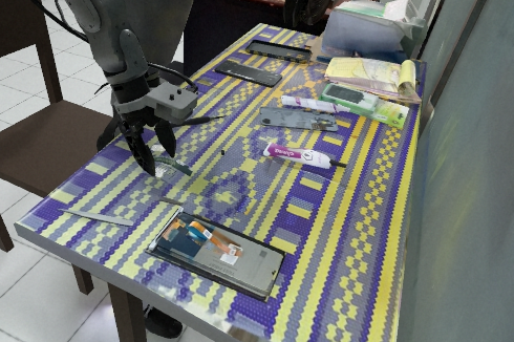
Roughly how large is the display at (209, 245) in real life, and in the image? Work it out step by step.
True size ≈ 16.4 cm
Endpoints: (168, 228), (276, 275)
Size in pixels = sqrt((276 - 168)^2 + (275 - 228)^2) = 118 px
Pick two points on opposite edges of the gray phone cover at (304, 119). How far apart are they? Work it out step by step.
True size ≈ 16.3 cm
Endpoints: (259, 115), (336, 122)
Size in pixels = sqrt((336 - 259)^2 + (122 - 115)^2) = 77 px
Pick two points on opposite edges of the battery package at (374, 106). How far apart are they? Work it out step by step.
True size ≈ 19.1 cm
Endpoints: (323, 90), (405, 117)
Size in pixels = sqrt((405 - 323)^2 + (117 - 90)^2) = 86 px
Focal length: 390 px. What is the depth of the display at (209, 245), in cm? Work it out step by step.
Depth = focal length * true size / size in pixels = 390 * 16.4 / 118 = 54.2 cm
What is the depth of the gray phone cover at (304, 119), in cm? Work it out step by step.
Depth = focal length * true size / size in pixels = 390 * 16.3 / 77 = 82.6 cm
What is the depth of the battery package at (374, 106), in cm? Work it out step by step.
Depth = focal length * true size / size in pixels = 390 * 19.1 / 86 = 86.6 cm
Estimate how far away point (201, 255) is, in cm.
52.5
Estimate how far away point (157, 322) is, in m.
1.243
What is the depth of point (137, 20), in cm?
72.6
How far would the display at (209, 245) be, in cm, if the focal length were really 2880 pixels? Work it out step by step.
Depth = focal length * true size / size in pixels = 2880 * 16.4 / 118 = 400.3 cm
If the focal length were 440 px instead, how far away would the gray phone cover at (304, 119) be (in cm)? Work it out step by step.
Depth = focal length * true size / size in pixels = 440 * 16.3 / 77 = 93.1 cm
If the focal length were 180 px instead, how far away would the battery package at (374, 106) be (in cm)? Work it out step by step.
Depth = focal length * true size / size in pixels = 180 * 19.1 / 86 = 40.0 cm
